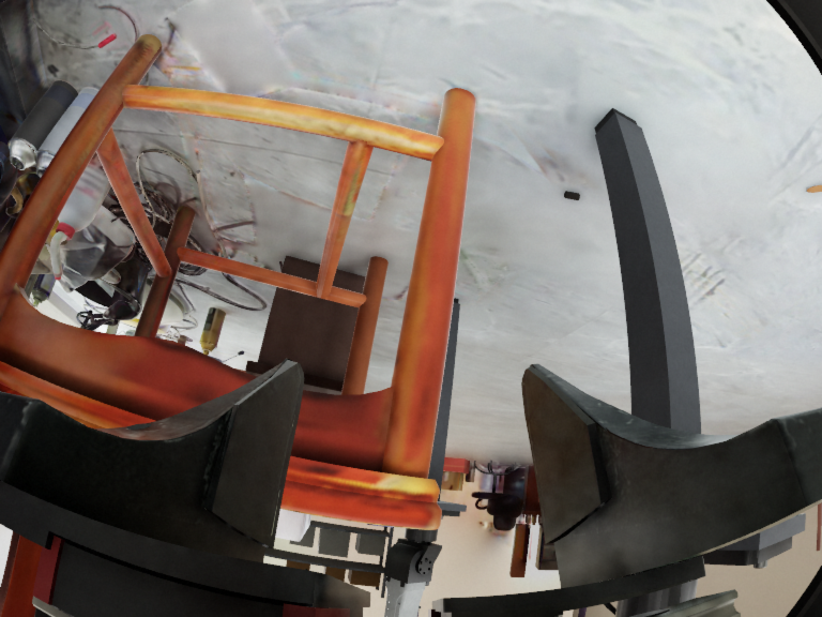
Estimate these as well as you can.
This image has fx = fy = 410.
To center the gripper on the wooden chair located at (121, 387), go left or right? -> Pretty sure it's left.
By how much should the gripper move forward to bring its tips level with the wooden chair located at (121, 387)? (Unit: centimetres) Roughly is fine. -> Around 3 centimetres forward.
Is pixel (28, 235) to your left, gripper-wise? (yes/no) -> yes
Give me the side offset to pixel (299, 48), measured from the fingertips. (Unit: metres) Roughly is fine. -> Should be 0.13 metres to the left.
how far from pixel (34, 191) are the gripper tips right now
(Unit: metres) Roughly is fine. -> The fingertips are 0.37 metres from pixel (34, 191).
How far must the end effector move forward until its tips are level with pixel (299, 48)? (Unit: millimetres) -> It's 382 millimetres.
